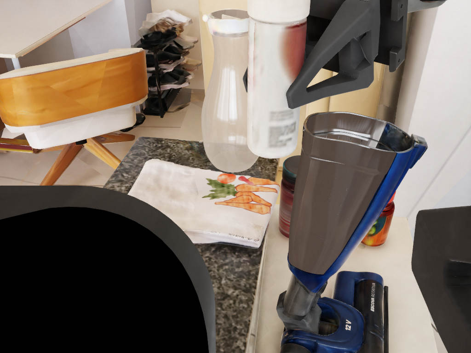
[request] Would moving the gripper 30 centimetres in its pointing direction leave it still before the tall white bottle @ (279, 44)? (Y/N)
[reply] N
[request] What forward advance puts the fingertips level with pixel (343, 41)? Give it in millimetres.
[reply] Looks like 215 millimetres.
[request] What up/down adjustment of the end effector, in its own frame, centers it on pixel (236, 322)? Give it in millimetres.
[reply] For the arm to point straight at pixel (236, 322), its up/down shift in the gripper frame is 232 millimetres down.
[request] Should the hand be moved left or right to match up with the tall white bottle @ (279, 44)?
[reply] Easy: right.
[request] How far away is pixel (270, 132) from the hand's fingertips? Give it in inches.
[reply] Looks like 8.7 inches.
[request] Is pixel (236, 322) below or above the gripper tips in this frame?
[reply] Pixel (236, 322) appears below the gripper tips in the frame.
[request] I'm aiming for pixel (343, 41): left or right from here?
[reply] It's right for pixel (343, 41).
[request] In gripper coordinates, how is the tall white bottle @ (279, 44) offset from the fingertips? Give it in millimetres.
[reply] You'd move 32 millimetres right, 48 millimetres up and 197 millimetres forward.
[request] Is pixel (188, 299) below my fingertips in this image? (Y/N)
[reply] Y.
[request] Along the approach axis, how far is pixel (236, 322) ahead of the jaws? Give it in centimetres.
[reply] Around 32.2 centimetres forward.
